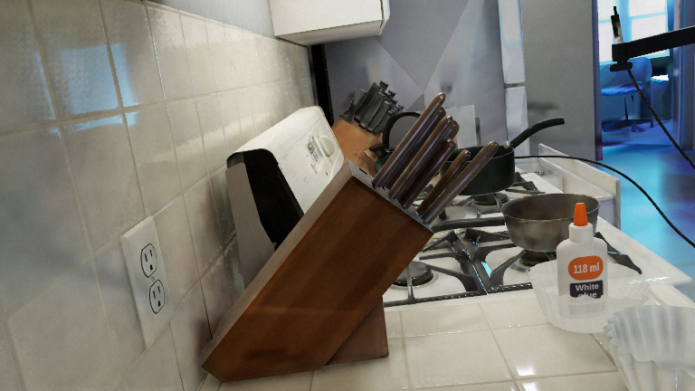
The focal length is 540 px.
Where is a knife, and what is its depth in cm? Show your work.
Location: (396, 187)
Edge pixels: (390, 199), (450, 115)
Apparent span = √((450 − 390)² + (199 − 115)²) = 103 px
Real span ≈ 11.4 cm
Depth = focal length × real span / apparent span = 540 × 11.4 / 103 = 59.8 cm
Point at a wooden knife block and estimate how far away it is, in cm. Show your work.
Location: (324, 295)
Edge pixels: (270, 257), (389, 350)
Apparent span = √((389 − 270)² + (350 − 257)²) = 151 px
Real span ≈ 18.3 cm
Depth = focal length × real span / apparent span = 540 × 18.3 / 151 = 65.4 cm
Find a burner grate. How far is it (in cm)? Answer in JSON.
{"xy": [488, 279], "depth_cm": 84.3}
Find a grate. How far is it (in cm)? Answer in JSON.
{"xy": [449, 240], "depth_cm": 102.2}
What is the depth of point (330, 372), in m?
0.63
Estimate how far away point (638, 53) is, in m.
0.81
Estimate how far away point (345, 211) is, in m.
0.59
